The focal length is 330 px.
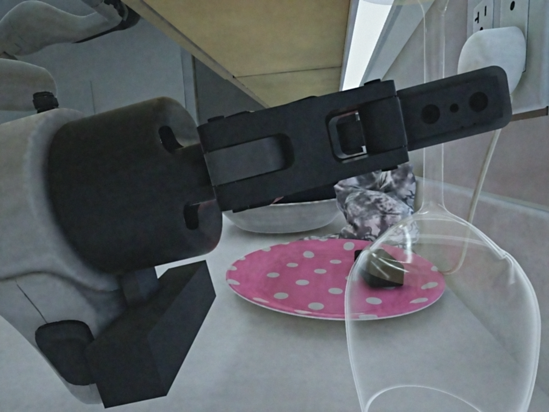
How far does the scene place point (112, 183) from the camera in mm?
122

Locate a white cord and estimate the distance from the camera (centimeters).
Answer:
(495,137), 22.4 centimeters

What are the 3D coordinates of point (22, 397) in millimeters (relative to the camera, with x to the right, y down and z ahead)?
(-160, 122, 212)

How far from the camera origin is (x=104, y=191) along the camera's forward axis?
12.3cm

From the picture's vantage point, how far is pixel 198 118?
1.559 meters

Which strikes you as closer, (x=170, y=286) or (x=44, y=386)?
(x=170, y=286)

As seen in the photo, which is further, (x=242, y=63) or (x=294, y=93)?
(x=294, y=93)

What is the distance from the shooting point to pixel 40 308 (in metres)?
0.132

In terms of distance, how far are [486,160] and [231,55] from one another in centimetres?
48.7

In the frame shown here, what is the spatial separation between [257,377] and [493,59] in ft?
0.821

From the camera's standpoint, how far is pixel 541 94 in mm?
194

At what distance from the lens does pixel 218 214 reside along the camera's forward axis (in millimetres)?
174

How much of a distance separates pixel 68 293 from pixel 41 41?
3.579ft

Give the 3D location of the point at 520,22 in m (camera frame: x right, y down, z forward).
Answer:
(0.154, -0.115, 0.209)

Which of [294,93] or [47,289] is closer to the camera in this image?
[47,289]

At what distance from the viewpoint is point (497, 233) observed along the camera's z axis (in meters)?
0.239

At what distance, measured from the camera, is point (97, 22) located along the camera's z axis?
3.044 ft
